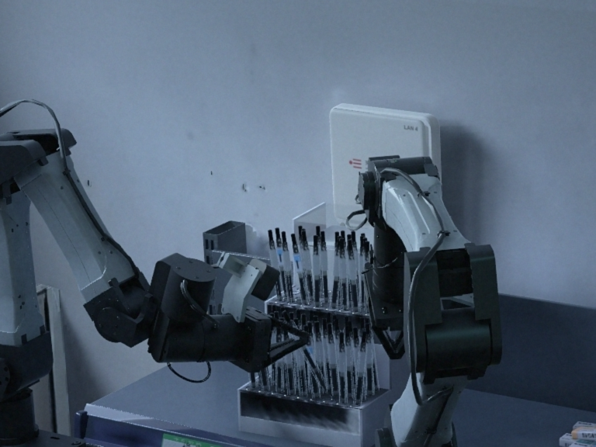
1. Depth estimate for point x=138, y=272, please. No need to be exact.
2.7 meters
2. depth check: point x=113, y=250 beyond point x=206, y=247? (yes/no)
no
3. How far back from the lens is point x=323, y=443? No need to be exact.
2.8 meters
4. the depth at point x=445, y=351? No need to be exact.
2.3 meters
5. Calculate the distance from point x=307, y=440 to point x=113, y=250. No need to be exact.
0.4 meters
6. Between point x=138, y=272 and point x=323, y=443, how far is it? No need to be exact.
0.3 meters
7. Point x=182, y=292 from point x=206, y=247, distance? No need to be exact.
0.6 meters
